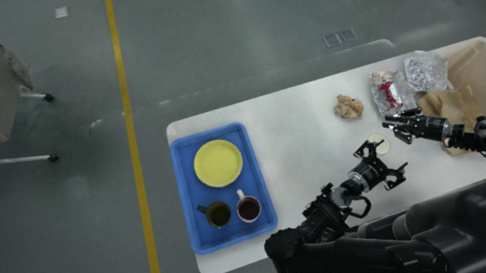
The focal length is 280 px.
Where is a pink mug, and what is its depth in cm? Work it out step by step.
Pixel: (248, 213)
Edge pixels: (249, 196), (249, 222)
Apparent size = 222 - 196 = 26 px
Physical size ≈ 8.7 cm
Distance from the camera = focal length × physical size / apparent size = 280 × 8.7 / 26 = 93.7 cm
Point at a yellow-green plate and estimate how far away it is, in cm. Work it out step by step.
Pixel: (212, 159)
Edge pixels: (194, 163), (242, 163)
Apparent size = 242 - 194 = 48 px
Physical size ≈ 18.4 cm
Distance from the camera = focal length × physical size / apparent size = 280 × 18.4 / 48 = 107.3 cm
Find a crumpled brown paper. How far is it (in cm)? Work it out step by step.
Pixel: (354, 109)
Edge pixels: (336, 105), (361, 111)
Apparent size = √((361 - 336)² + (111 - 105)²) = 26 px
Physical size ≈ 10.0 cm
Distance from the camera = focal length × physical size / apparent size = 280 × 10.0 / 26 = 107.7 cm
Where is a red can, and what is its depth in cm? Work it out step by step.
Pixel: (390, 97)
Edge pixels: (383, 83), (396, 111)
Apparent size = √((396 - 383)² + (111 - 83)²) = 31 px
Physical size ≈ 12.6 cm
Distance from the camera = focal length × physical size / apparent size = 280 × 12.6 / 31 = 113.8 cm
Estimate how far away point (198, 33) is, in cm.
230.5
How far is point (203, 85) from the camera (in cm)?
210.2
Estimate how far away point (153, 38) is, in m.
2.296
